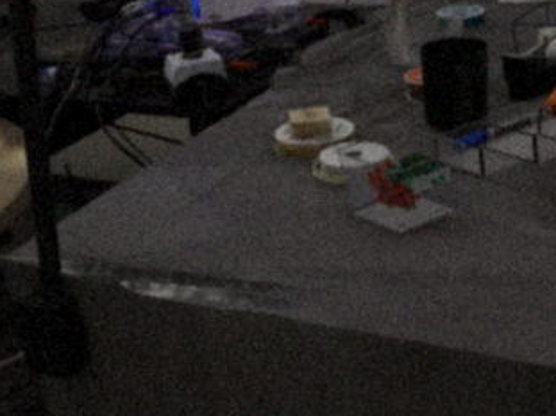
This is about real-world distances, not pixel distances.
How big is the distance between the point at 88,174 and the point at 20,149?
63.16 inches

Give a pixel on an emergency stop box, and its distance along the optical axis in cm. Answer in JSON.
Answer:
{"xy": [186, 84], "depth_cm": 169.5}

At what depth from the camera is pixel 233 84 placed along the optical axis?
5.771 feet

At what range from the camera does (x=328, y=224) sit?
1243 millimetres

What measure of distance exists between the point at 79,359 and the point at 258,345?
23.0cm

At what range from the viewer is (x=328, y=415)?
1.09 meters

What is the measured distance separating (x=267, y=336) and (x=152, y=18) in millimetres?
903

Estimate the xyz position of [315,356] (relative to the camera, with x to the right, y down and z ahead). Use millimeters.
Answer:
(34, 136, 1062)

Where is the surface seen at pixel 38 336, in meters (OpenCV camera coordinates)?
(-0.252, 0.136, 1.197)

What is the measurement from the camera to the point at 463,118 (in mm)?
1420

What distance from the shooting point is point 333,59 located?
1.81 m

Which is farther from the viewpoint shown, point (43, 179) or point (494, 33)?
point (494, 33)

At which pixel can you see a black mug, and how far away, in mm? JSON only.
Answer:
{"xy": [467, 83], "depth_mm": 1399}

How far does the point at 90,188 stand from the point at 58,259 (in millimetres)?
2094

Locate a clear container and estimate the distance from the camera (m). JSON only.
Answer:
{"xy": [540, 140], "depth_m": 1.227}

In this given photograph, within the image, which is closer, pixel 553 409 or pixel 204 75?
pixel 553 409

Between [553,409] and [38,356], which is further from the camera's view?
[38,356]

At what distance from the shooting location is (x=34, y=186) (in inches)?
45.35

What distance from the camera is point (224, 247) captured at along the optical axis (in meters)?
1.21

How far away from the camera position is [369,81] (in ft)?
5.58
